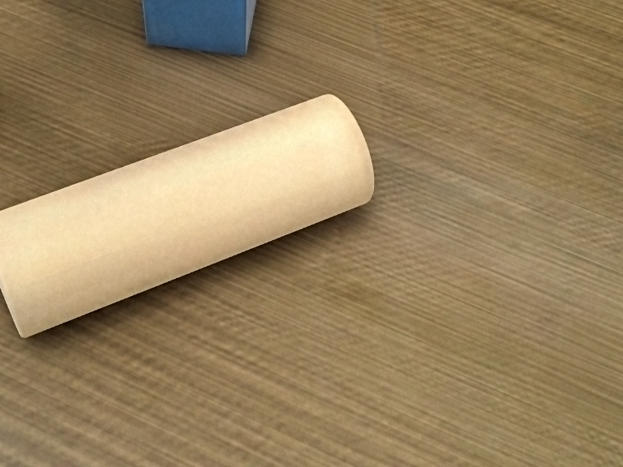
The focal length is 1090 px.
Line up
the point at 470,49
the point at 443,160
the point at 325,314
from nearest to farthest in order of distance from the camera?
1. the point at 325,314
2. the point at 443,160
3. the point at 470,49

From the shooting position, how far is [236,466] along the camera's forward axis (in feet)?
0.839

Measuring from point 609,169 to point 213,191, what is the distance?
0.387 ft

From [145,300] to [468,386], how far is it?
8.4 centimetres

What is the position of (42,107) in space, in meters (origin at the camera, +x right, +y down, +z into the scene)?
(-0.076, -0.036, 0.311)

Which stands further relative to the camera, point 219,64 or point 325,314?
point 219,64

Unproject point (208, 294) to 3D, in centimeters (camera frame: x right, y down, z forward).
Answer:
(-2.7, 1.6, 28.0)

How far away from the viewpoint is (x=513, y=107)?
12.61 inches

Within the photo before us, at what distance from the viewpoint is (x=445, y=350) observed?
10.84 inches

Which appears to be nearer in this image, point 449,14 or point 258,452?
point 258,452

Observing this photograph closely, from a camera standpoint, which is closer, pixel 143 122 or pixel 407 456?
pixel 407 456

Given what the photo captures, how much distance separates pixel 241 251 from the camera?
276mm

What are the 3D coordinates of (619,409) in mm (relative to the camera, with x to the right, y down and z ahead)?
(76, 43, 269)

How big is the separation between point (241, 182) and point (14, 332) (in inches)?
2.68

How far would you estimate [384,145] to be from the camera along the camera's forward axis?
0.310m

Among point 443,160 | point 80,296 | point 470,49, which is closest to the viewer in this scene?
point 80,296

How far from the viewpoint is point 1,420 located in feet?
0.849

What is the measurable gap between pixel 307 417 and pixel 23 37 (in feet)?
0.479

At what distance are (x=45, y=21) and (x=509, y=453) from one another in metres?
0.185

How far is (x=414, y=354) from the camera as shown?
0.274 meters

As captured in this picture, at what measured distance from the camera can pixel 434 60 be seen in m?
0.329

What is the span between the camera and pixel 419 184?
303mm
